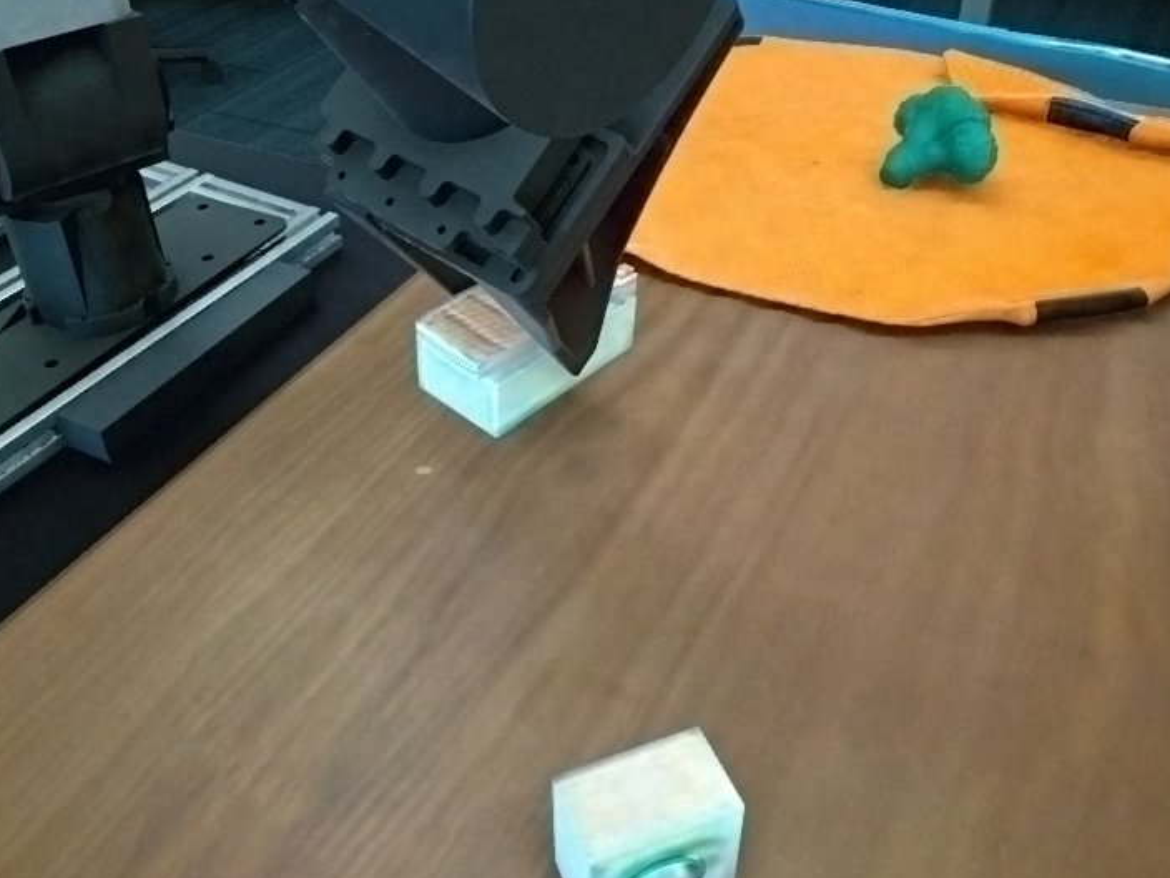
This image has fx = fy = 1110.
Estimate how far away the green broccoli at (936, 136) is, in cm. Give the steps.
Real span ≈ 3.8 cm
Endpoints: (933, 88), (939, 172)
Span in the image = sqrt((939 - 933)^2 + (172 - 88)^2) = 84 px
Distance = focal length * real span / span in the image = 1110 * 3.8 / 84 = 50.2 cm
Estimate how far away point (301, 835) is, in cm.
26.9
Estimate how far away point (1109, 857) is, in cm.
25.6
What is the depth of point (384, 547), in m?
0.345
